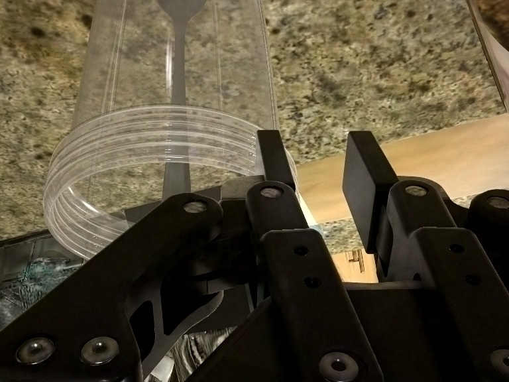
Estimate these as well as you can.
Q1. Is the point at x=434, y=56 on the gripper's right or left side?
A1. right

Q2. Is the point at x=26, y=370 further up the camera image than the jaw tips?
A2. no

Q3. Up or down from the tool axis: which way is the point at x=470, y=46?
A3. down

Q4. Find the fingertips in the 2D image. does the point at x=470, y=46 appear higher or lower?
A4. higher

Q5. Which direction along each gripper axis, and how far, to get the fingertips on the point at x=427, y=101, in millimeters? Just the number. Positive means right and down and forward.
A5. [139, 83, 262]

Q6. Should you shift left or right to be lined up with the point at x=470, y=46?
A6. right

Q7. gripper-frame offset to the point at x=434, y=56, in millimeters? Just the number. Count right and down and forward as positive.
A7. [129, 38, 237]

